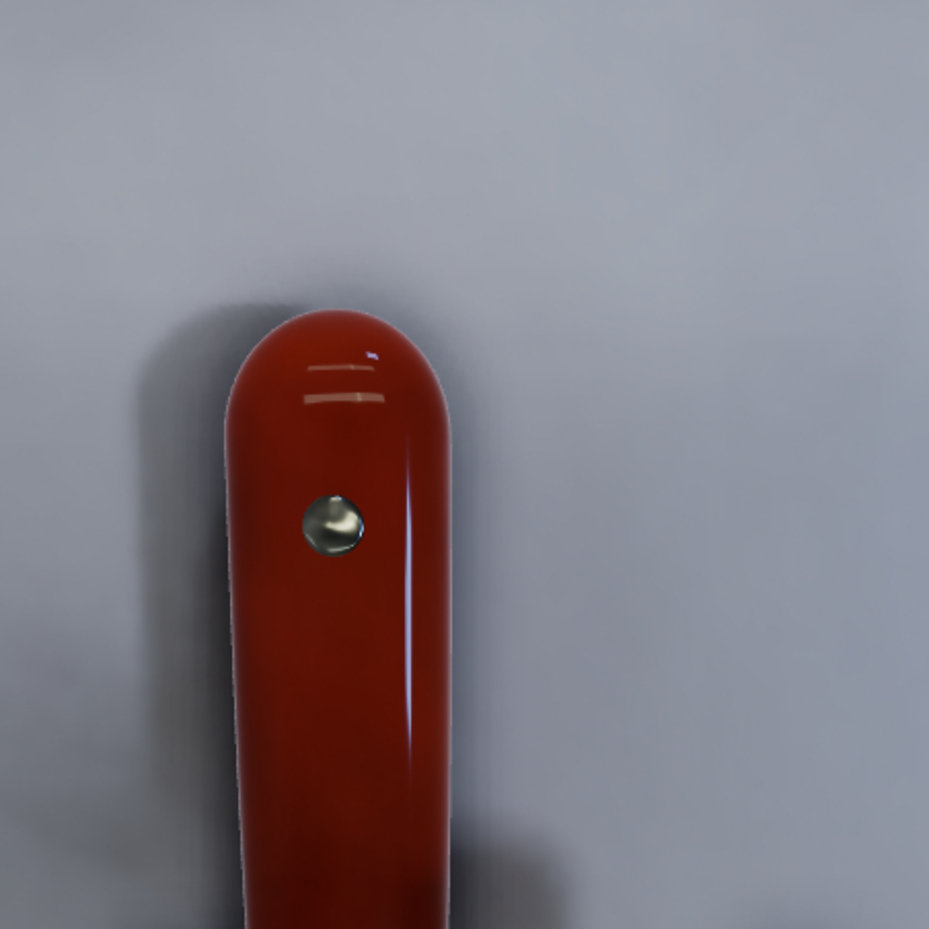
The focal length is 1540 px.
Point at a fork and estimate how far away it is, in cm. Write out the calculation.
Location: (331, 765)
Edges: (242, 888), (450, 888)
Apparent size = 450 - 242 = 208 px
True size ≈ 1.7 cm
Depth = focal length * true size / apparent size = 1540 * 1.7 / 208 = 12.6 cm
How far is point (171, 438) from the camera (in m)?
0.130
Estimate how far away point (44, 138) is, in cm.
12.6
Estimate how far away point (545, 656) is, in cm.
13.3
